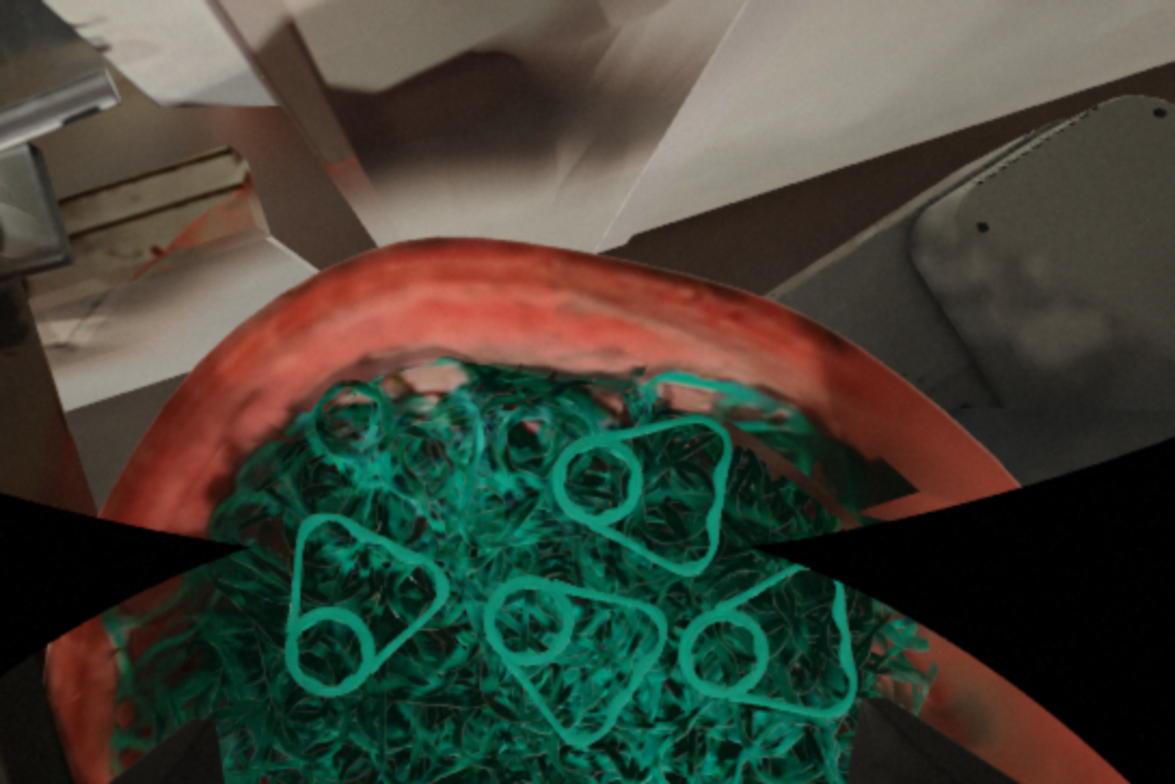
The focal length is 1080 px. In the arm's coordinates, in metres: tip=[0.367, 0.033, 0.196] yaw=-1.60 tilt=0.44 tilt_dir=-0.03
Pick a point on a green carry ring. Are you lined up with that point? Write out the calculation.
Green carry ring: pixel (566, 612)
Where the gripper would land: (512, 511)
Offset right in the image ~ 0.019 m
Offset up in the image ~ -0.034 m
Image right, in the arm's axes = (cos(yaw), sin(yaw)) = (cos(-1.60), sin(-1.60)) = (-0.029, -1.000)
Image up, in the arm's axes = (-sin(yaw), cos(yaw)) = (1.000, -0.029)
Move = offset right * image right + offset up * image up = 0.019 * (-0.029, -1.000) + (-0.034) * (1.000, -0.029) = (-0.035, -0.018) m
New position = tip + move = (0.367, 0.033) + (-0.035, -0.018) = (0.332, 0.015) m
Length of the move = sqrt((-0.035)**2 + (-0.018)**2) = 0.039 m
Lined up (within 0.02 m)? 0.039 >= 0.02, so no
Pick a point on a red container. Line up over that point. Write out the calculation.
Red container: pixel (335, 312)
Where the gripper would land: (512, 511)
Offset right in the image ~ -0.063 m
Offset up in the image ~ 0.073 m
Image right, in the arm's axes = (cos(yaw), sin(yaw)) = (cos(-1.60), sin(-1.60)) = (-0.029, -1.000)
Image up, in the arm's axes = (-sin(yaw), cos(yaw)) = (1.000, -0.029)
Move = offset right * image right + offset up * image up = -0.063 * (-0.029, -1.000) + 0.073 * (1.000, -0.029) = (0.075, 0.061) m
New position = tip + move = (0.367, 0.033) + (0.075, 0.061) = (0.442, 0.094) m
Length of the move = sqrt(0.075**2 + 0.061**2) = 0.097 m
Lined up to begin with (within 0.02 m)? 0.097 >= 0.02, so no
